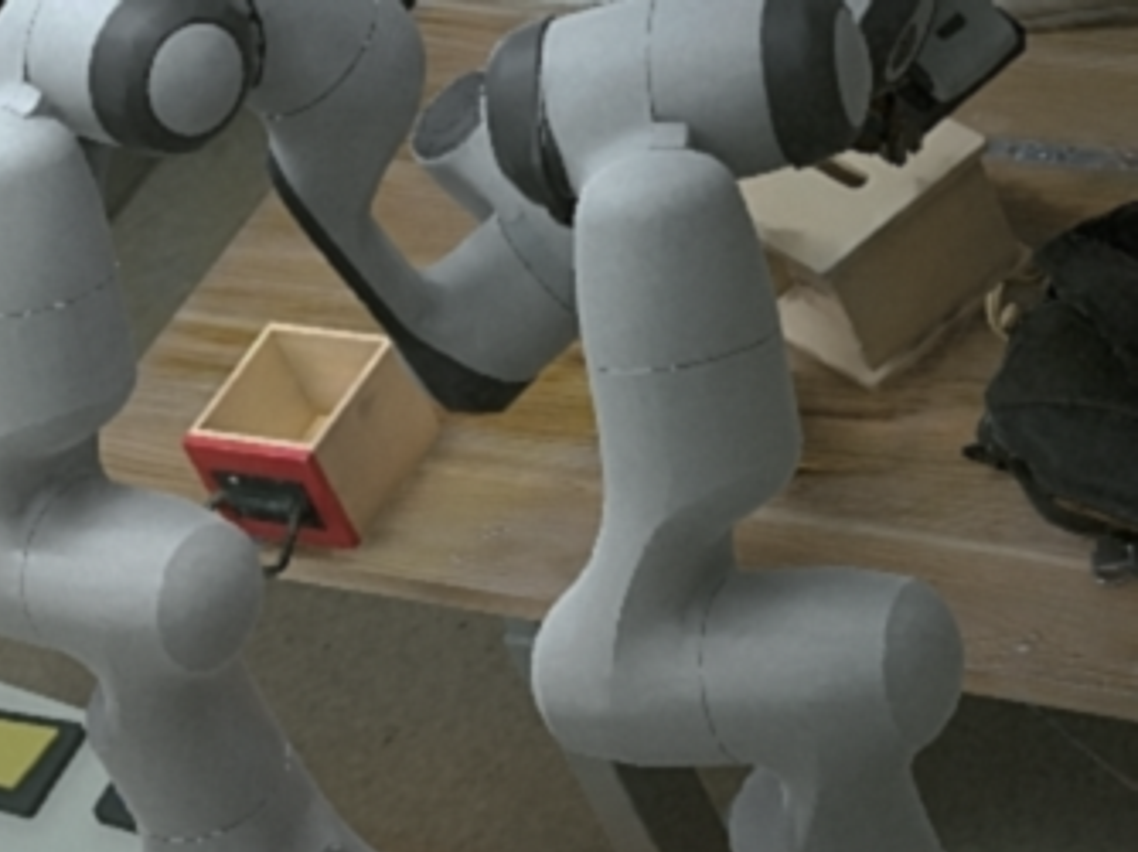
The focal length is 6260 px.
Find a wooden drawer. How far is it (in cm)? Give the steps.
Pixel: (335, 441)
Opposite edges: (225, 383), (388, 503)
Apparent size = sqrt((388 - 225)**2 + (503 - 383)**2) = 202 px
True size ~ 14.4 cm
Distance = focal length * true size / apparent size = 6260 * 14.4 / 202 = 446.3 cm
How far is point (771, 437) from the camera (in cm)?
346.1
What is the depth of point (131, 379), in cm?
379.5
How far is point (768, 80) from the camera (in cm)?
345.0
